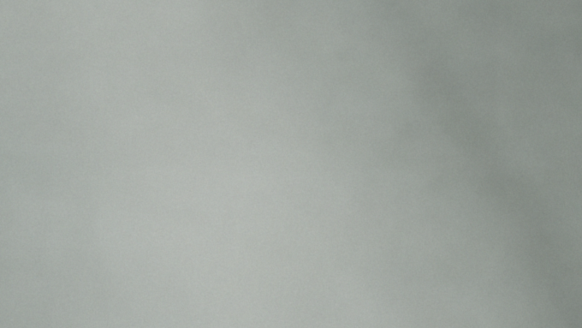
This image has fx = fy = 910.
Q1. The point at (443, 213) — depth? Answer in a sentence.
A1. The distance between the lens and the point at (443, 213) is 21.9 centimeters.

Q2. Can you measure the point at (494, 237) to the point at (241, 107)? Answer in a sentence.
A2. From the point at (494, 237) to the point at (241, 107) it is 7.2 centimeters.

Q3. i need the depth for the point at (201, 15)
Answer in a sentence.
A3. The range from the camera to the point at (201, 15) is 25.2 centimeters.

Q4. For this image, is the point at (506, 85) less than 40 centimeters away from the camera? Write 1 for yes and 0 for no.
A4. 1

